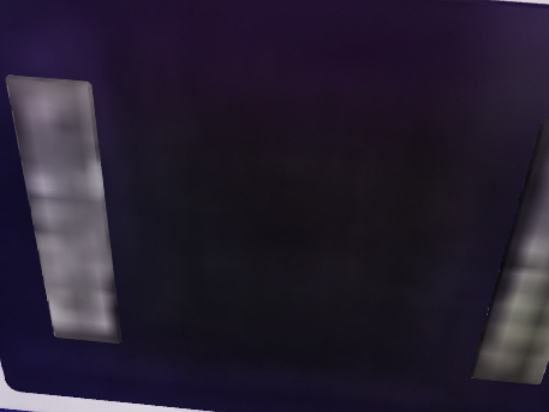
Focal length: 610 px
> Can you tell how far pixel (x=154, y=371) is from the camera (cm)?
8.0
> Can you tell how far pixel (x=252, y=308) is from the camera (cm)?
7.3
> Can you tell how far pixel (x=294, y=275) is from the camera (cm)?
7.0
